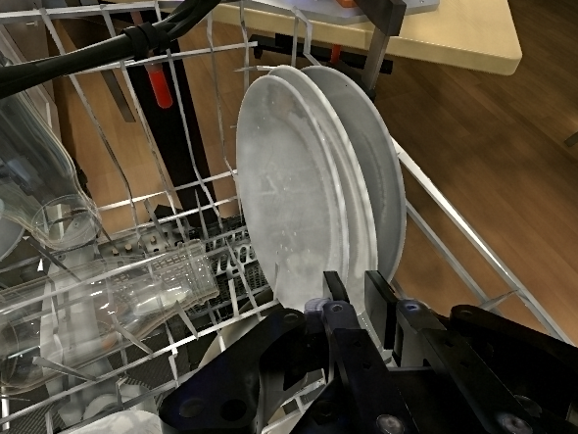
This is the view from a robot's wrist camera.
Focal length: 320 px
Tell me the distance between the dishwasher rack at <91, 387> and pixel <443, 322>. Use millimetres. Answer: 307 mm.
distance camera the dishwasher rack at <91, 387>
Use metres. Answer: 0.284 m.
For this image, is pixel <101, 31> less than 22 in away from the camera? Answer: Yep.
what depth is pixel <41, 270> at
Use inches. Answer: 11.7 in.
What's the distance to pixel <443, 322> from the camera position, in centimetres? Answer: 12.1 cm.
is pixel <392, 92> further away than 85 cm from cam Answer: Yep.
